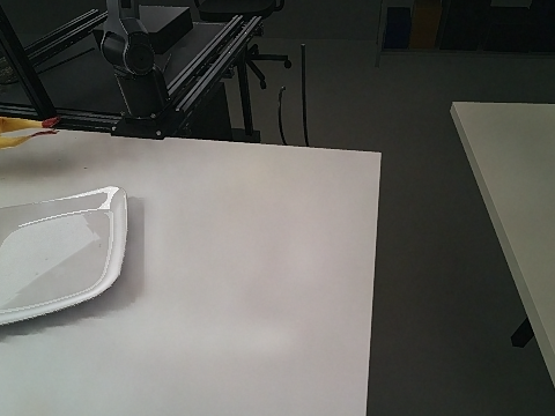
What's the depth of the white plate at [27, 270] in this frame?
approx. 0.531 m

What's the z-distance of the spot at pixel [95, 280] from the camera?
approx. 0.509 m

What's the distance to the spot at pixel [68, 168] from the camera position?
approx. 0.717 m

